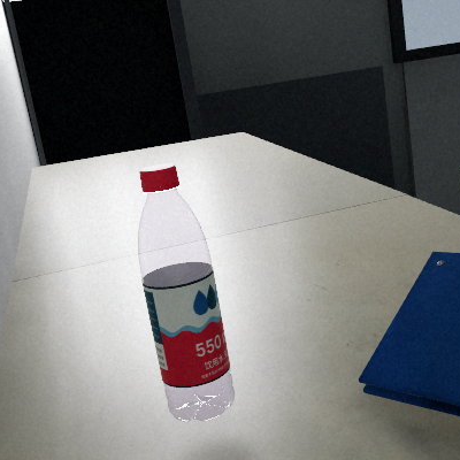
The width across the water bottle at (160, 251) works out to 0.06m.
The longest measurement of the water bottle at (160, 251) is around 0.21m.
